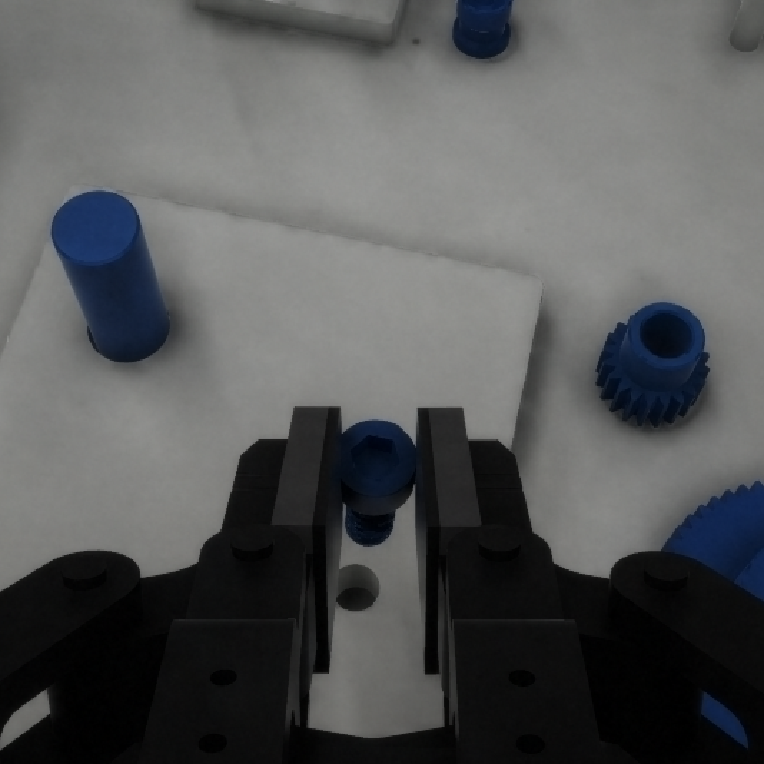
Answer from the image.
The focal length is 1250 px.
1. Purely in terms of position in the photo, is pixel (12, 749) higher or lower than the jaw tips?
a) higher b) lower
b) lower
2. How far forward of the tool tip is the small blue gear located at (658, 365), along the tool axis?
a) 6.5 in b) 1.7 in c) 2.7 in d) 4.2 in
c) 2.7 in
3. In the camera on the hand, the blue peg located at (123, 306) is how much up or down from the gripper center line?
up 0.2 in
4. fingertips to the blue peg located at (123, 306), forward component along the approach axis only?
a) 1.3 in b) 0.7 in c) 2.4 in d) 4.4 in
c) 2.4 in
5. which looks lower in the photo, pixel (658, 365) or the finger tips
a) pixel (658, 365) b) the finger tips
b) the finger tips
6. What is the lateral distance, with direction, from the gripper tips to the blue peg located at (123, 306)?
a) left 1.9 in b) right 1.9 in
a) left 1.9 in
